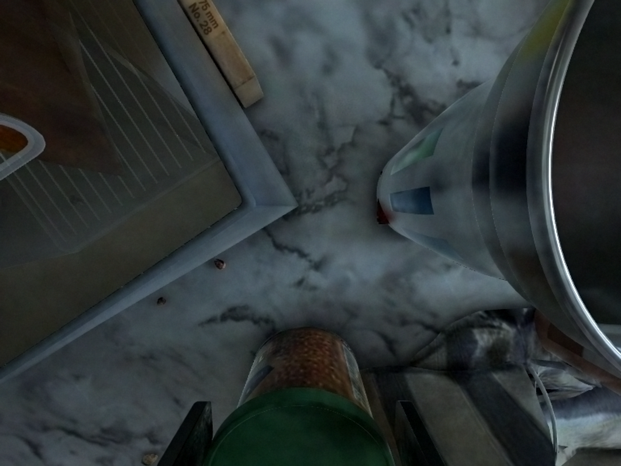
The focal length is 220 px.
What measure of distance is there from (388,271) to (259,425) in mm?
118

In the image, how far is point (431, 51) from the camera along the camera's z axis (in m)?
0.145

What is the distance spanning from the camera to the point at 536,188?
3.3cm

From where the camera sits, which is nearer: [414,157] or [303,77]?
[414,157]

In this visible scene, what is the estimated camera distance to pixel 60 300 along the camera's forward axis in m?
0.160

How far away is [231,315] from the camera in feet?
0.542

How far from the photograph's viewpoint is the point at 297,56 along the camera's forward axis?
0.144 meters

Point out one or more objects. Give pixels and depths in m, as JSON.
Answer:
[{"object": "large flat box", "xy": [61, 314], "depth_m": 0.161}]

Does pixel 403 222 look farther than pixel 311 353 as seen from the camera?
No

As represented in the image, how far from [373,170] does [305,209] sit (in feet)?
0.181

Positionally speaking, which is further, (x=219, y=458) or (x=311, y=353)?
(x=311, y=353)

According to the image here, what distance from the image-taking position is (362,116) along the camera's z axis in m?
0.149

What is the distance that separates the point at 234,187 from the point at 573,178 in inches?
7.06

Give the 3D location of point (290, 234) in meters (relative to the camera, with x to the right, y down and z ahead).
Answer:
(-0.014, 0.001, 0.158)

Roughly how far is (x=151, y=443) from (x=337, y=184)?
25.5 centimetres

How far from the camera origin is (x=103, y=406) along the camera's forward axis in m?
0.173

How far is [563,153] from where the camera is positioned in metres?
0.099

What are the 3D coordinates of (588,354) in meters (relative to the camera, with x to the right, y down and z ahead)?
(0.164, 0.072, 0.128)
